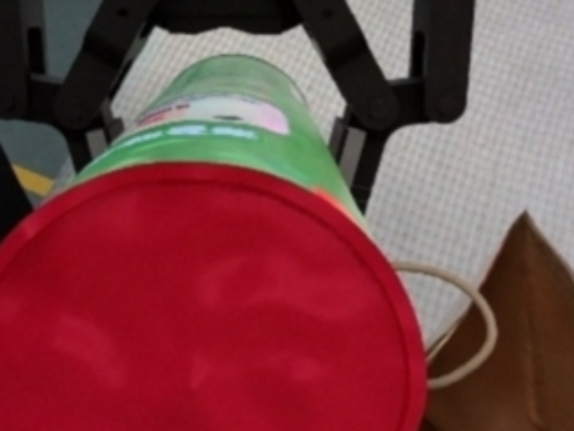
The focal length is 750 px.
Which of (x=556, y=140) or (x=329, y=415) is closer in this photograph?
(x=329, y=415)

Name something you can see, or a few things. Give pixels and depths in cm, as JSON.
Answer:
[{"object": "green can", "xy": [186, 406], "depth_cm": 10.5}]

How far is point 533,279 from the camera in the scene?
0.335 meters

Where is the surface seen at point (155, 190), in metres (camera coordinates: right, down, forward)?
(-0.017, -0.003, 0.098)

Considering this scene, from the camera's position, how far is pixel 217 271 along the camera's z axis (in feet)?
0.333

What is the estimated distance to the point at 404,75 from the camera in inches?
27.94

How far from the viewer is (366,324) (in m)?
0.104

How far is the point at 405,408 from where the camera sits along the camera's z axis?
106 mm

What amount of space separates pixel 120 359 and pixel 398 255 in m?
0.526

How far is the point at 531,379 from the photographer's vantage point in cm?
38.4

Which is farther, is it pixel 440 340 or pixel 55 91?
pixel 440 340

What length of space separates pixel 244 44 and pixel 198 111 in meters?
0.594

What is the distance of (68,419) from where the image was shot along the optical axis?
0.348 feet

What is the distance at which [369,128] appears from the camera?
8.36 inches

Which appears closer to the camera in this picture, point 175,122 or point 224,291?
point 224,291

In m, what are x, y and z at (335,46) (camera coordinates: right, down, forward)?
(0.013, -0.045, 0.201)

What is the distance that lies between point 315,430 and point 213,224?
3.4 cm
